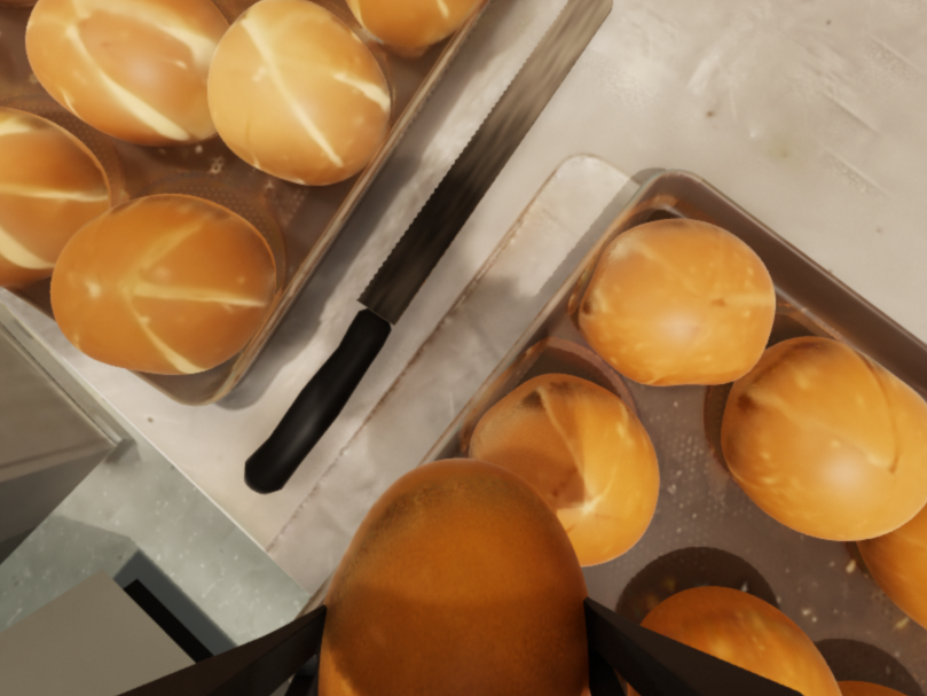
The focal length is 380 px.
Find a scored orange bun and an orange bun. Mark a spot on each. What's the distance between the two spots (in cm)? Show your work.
Scored orange bun: at (821, 435), depth ≈ 18.5 cm
Orange bun: at (425, 658), depth ≈ 10.1 cm
Gap in the image plane ≈ 18.5 cm
Depth gap = 18.5 − 10.1 = 8.4 cm
Straight-line distance = √(gap in the image plane² + depth gap²) = √(18.5² + 8.4²) = 20.3 cm
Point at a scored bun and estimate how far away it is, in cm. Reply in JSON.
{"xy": [131, 32], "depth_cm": 20.3}
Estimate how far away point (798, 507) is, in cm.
19.2
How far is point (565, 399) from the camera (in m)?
0.196
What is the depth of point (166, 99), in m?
0.218
